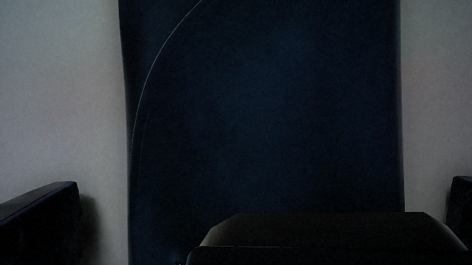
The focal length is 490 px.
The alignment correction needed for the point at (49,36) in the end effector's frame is 6.1 centimeters left and 4.4 centimeters up.
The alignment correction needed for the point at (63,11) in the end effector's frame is 5.7 centimeters left and 5.1 centimeters up.
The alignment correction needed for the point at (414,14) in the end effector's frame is 4.3 centimeters right and 5.0 centimeters up.
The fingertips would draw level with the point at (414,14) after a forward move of 2.1 centimeters.
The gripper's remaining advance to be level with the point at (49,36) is 2.0 centimeters.
